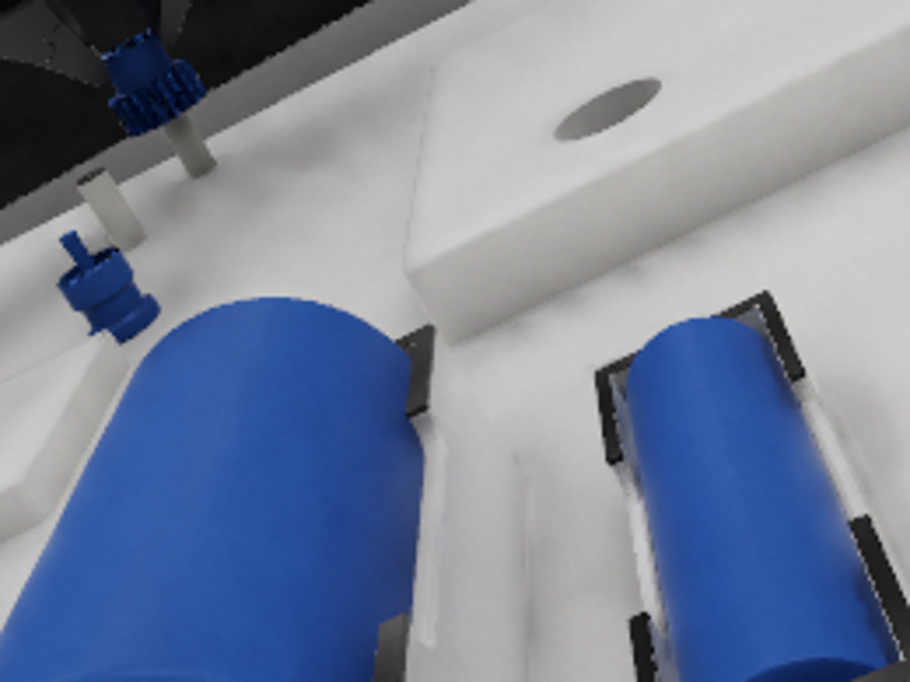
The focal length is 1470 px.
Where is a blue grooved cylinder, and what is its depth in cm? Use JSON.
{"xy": [120, 299], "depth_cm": 27.3}
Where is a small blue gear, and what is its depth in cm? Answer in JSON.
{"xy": [145, 61], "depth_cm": 35.9}
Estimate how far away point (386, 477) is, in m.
0.124
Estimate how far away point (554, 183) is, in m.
0.190
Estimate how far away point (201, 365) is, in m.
0.132
